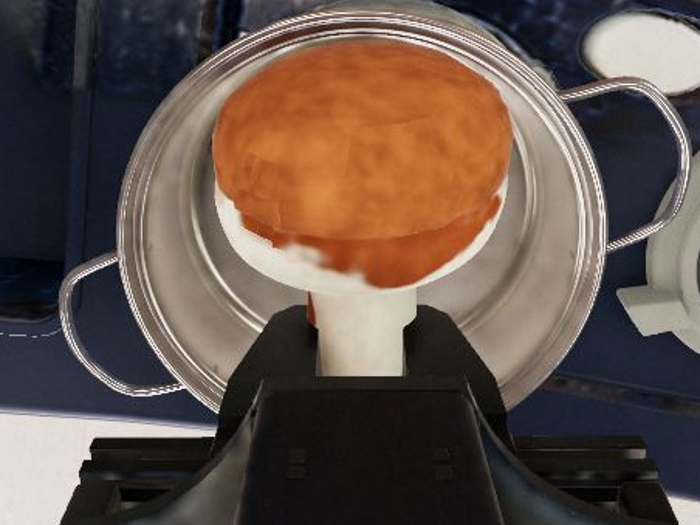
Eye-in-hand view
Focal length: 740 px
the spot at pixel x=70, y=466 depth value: 1144 millimeters.
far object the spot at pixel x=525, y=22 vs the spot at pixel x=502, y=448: The spot at pixel x=525, y=22.
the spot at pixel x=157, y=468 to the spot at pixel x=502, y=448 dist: 60 millimeters.
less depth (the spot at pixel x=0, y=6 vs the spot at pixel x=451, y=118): The spot at pixel x=451, y=118.
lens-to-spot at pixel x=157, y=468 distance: 127 millimeters.
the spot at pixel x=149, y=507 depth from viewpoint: 108 millimeters.
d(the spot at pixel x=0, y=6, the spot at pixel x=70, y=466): 1073 millimeters.
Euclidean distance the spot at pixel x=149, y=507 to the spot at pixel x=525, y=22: 135 millimeters.
